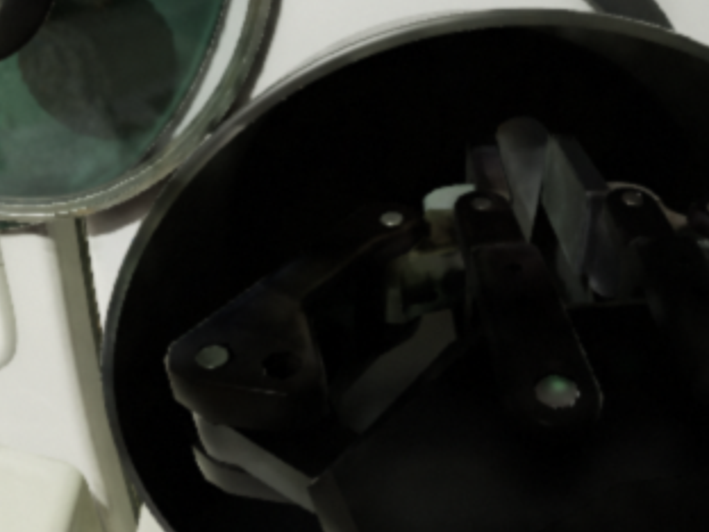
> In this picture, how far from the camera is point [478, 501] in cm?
~6.9 cm
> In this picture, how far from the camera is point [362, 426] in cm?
~25.7 cm
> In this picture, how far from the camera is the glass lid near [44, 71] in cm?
~17.8 cm
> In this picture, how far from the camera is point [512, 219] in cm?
~11.6 cm
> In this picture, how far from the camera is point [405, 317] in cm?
~12.6 cm
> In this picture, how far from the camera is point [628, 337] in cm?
~9.0 cm
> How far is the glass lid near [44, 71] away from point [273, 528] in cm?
~16.0 cm
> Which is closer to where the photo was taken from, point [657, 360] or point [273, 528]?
point [657, 360]
